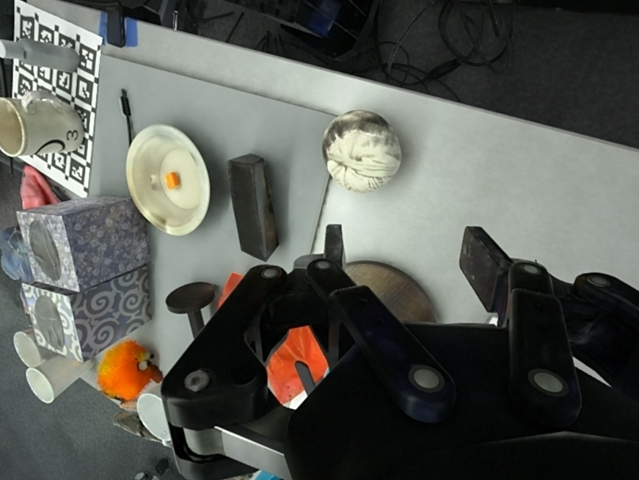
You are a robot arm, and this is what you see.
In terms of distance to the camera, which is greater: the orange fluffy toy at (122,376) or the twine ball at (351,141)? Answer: orange fluffy toy
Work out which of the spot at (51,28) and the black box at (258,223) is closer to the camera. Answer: black box at (258,223)
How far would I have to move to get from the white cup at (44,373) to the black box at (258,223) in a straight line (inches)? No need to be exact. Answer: 23
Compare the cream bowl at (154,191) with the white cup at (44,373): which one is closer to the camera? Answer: cream bowl
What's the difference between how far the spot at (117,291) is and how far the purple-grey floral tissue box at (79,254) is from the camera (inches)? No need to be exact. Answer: 3
